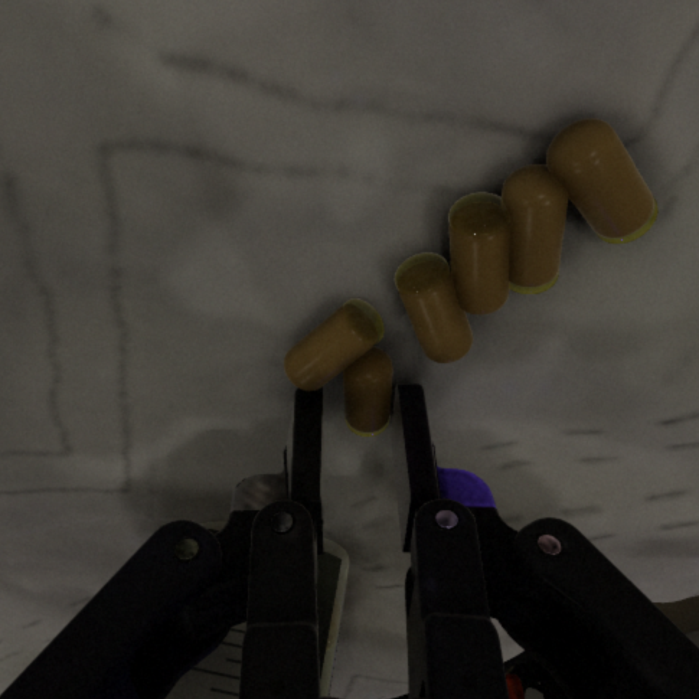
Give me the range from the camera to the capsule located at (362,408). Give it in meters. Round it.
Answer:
0.14 meters.
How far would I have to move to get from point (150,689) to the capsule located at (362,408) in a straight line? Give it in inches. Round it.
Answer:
3 inches.
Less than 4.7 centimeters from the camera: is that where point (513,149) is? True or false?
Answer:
False.
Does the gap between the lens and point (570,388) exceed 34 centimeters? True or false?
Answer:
False.
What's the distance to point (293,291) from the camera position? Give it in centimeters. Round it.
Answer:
13 centimeters.
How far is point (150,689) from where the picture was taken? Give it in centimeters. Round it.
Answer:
11 centimeters.
